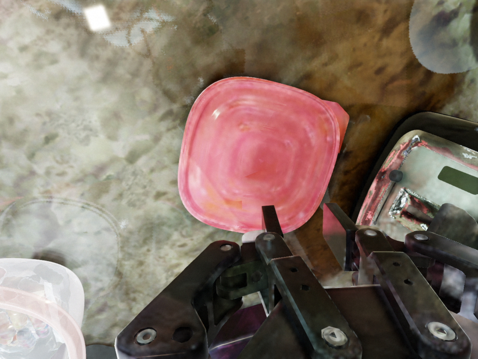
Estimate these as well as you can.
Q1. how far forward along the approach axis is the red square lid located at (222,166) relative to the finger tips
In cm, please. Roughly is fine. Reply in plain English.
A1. In the gripper's forward direction, the gap from the tips to the red square lid located at (222,166) measures 12 cm.

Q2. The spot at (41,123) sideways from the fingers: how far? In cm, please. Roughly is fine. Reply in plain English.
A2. The left/right gap between the gripper fingers and the spot at (41,123) measures 21 cm left.

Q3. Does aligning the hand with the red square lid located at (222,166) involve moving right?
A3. no

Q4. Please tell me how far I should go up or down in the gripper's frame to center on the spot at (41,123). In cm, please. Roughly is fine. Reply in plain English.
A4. The gripper's vertical error to the spot at (41,123), expressed in its own frame, is 4 cm up.

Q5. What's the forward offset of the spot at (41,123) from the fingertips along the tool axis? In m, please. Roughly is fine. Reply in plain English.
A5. The forward offset of the spot at (41,123) from the gripper's fingertips along the approach axis is 0.11 m.

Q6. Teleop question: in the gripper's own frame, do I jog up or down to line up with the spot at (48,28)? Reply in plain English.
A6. In the gripper frame, pointing straight at the spot at (48,28) requires the gripper to move up.

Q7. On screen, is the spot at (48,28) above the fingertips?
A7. Yes.

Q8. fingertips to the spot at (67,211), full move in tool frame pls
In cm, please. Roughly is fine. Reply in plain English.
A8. Measured from the fingertips in the gripper frame, the spot at (67,211) lies 21 cm left, 4 cm down and 12 cm forward.

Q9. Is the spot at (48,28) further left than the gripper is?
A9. yes

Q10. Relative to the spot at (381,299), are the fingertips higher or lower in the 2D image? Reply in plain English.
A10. In the 2D image, the fingertips appear higher than the spot at (381,299).

